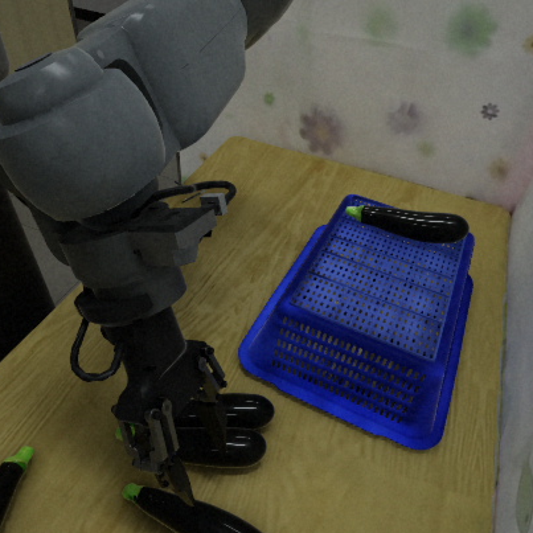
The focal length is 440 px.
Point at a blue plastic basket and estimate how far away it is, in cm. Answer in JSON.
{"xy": [442, 376], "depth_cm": 47.0}
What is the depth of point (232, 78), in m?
0.38
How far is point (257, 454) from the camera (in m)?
0.46
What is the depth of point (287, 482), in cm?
47.7
